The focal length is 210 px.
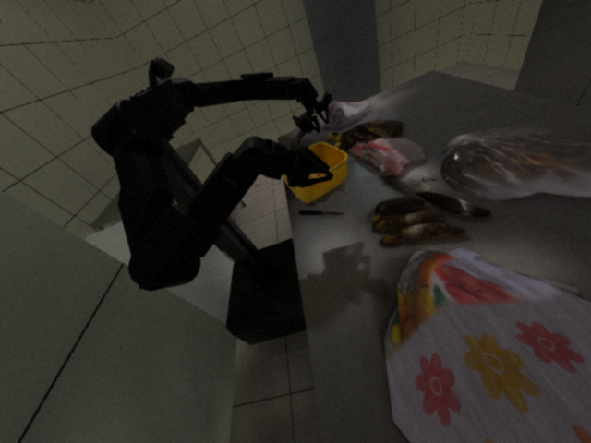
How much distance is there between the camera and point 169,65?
0.635m

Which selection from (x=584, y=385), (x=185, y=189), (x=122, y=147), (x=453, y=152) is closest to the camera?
(x=584, y=385)

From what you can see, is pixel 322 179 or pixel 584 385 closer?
pixel 584 385

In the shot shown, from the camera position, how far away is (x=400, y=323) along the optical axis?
379mm

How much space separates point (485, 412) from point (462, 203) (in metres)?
0.383

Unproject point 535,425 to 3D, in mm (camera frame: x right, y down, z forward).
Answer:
(293, 250, 258)

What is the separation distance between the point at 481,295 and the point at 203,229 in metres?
0.519

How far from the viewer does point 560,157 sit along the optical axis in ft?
1.518

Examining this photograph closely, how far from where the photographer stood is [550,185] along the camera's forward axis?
0.452 meters

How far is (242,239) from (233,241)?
0.417 feet

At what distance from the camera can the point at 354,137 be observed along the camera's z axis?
839 millimetres

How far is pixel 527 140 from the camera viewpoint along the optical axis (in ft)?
1.650

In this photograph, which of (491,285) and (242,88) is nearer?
(491,285)

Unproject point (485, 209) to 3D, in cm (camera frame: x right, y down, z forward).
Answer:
(42.4, -2.6, 47.1)

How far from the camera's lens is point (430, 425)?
11.52 inches

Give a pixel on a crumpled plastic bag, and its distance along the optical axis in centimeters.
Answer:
(495, 155), 51.7 centimeters

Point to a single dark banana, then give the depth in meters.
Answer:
(471, 209), 0.476 meters

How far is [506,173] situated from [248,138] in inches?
23.67

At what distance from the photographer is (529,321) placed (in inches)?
12.64
